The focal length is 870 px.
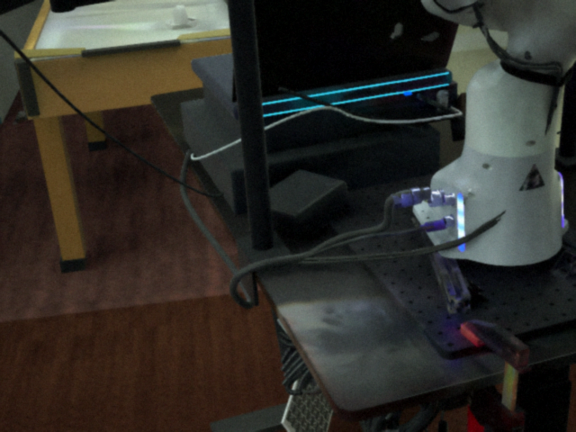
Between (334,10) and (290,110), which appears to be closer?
(334,10)

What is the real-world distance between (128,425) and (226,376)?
11.65 inches

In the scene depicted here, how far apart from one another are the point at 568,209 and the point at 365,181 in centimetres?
31.9

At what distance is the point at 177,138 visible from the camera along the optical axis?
169.9cm

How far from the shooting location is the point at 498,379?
97.1 centimetres

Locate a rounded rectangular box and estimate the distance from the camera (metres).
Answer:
(315, 205), 1.259 metres

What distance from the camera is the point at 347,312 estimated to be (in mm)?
1098

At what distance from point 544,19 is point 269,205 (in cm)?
45.2

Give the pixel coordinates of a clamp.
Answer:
(488,411)

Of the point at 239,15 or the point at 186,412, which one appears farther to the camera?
the point at 186,412

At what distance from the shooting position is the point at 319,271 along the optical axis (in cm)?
119.6

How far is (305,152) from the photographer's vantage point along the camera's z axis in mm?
1383

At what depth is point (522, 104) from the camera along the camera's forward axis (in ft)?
3.292

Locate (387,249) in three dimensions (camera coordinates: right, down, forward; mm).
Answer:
(139, 47, 1213)

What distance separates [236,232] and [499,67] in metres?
0.494

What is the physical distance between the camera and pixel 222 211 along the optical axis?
1.386 meters

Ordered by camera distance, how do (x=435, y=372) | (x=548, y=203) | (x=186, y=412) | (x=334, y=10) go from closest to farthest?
(x=435, y=372) → (x=548, y=203) → (x=334, y=10) → (x=186, y=412)

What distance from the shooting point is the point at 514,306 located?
106.4 centimetres

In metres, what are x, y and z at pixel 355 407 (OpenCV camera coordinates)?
(0.072, 0.205, 0.930)
